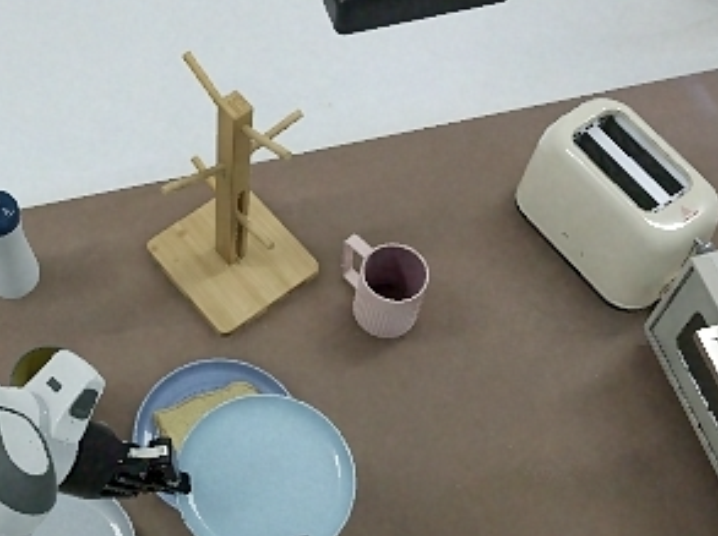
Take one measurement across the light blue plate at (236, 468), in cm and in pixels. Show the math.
Actual size ≈ 16.8 cm
Edge pixels: (191, 482), (354, 482)
Apparent size = 354 - 191 = 163 px
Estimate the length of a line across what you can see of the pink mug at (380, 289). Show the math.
Actual size ≈ 11.4 cm
Edge pixels: (371, 335), (389, 245)
Apparent size = sqrt((389 - 371)^2 + (335 - 245)^2) = 92 px
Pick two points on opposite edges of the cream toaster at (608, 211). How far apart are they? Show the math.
Actual size ≈ 19.4 cm
Edge pixels: (561, 259), (671, 149)
Apparent size = sqrt((671 - 561)^2 + (259 - 149)^2) = 156 px
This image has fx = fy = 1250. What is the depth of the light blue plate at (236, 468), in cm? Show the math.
Distance from the camera = focal length * actual size / apparent size = 1250 * 16.8 / 163 = 128.8 cm
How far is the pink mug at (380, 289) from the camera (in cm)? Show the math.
Distance from the camera = focal length * actual size / apparent size = 1250 * 11.4 / 92 = 154.9 cm
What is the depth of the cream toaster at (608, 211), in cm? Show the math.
Distance from the camera = focal length * actual size / apparent size = 1250 * 19.4 / 156 = 155.4 cm
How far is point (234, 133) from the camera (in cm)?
133.2
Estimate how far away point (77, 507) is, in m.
1.430
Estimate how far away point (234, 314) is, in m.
1.546
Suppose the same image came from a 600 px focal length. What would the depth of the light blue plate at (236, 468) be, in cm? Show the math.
Distance from the camera = focal length * actual size / apparent size = 600 * 16.8 / 163 = 61.8 cm
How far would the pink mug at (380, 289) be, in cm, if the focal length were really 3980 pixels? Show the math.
Distance from the camera = focal length * actual size / apparent size = 3980 * 11.4 / 92 = 493.2 cm
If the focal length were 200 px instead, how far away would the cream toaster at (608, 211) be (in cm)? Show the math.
Distance from the camera = focal length * actual size / apparent size = 200 * 19.4 / 156 = 24.9 cm
